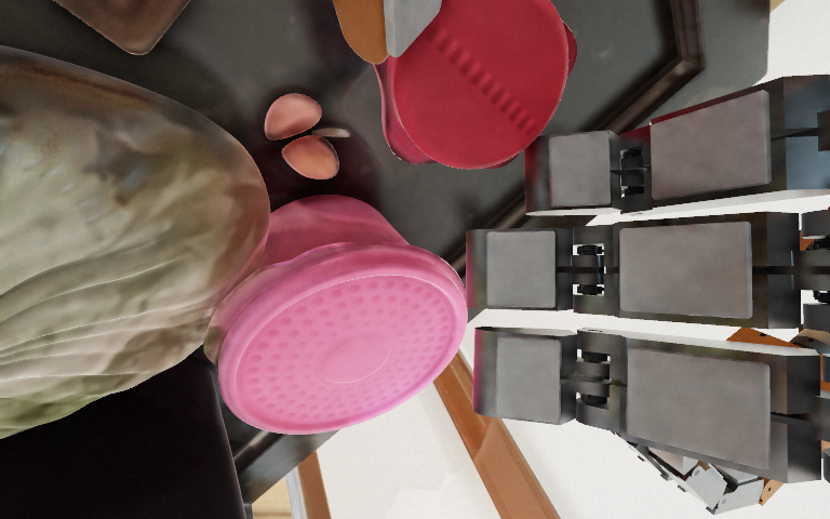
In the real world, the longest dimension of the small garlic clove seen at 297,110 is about 2.9 cm.
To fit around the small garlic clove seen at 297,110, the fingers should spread 1.9 cm.
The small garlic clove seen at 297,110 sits 20.5 cm from the camera.
